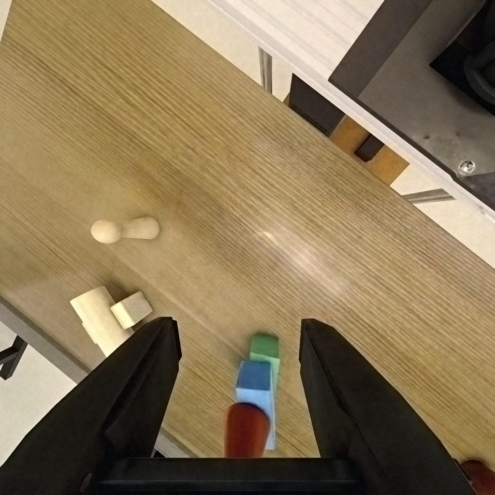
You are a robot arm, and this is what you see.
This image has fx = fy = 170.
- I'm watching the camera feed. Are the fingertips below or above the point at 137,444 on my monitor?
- above
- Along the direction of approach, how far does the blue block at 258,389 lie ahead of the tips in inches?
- 1.5 inches
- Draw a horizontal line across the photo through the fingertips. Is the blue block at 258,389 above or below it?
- below
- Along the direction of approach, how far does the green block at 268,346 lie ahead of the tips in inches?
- 3.1 inches
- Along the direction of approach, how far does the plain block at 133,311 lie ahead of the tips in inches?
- 3.8 inches
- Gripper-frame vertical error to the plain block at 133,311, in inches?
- down by 2.4 inches
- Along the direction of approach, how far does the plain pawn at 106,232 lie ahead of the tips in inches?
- 2.8 inches
